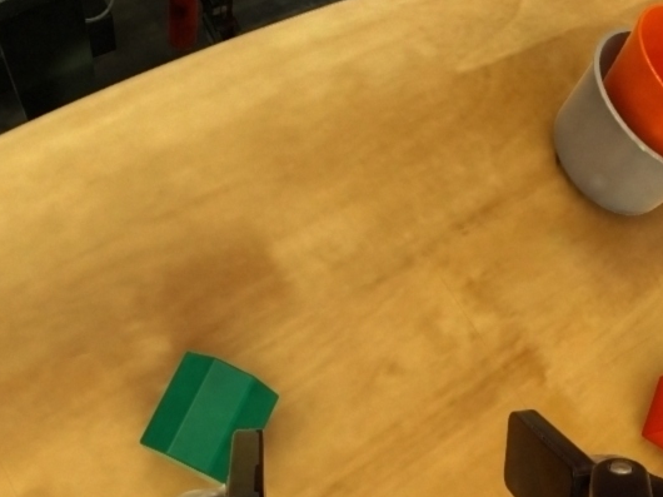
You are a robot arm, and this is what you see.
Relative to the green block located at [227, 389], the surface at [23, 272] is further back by 3.8 centimetres.
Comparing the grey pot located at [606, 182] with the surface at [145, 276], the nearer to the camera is the surface at [145, 276].
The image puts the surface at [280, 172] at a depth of 29.6 centimetres.
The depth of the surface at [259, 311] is 26.8 centimetres.
